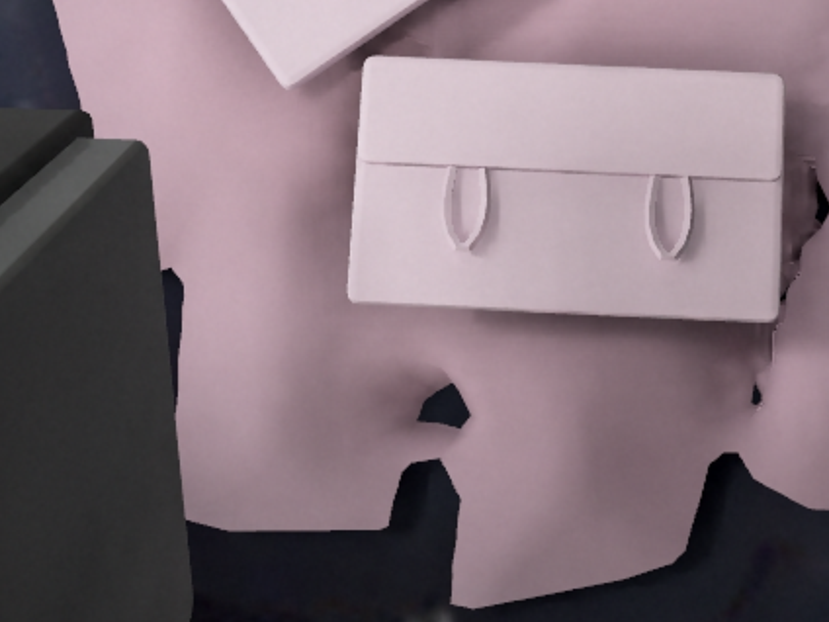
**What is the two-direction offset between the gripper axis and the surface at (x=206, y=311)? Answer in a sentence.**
Shift 1.4 in left and 0.7 in down.

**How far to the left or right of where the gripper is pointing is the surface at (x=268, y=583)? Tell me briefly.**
Estimate: 1.1 in left.

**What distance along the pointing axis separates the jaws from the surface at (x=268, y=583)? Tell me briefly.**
Approximately 1.6 in.

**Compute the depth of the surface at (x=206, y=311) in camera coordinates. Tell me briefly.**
Approximately 4.7 in.

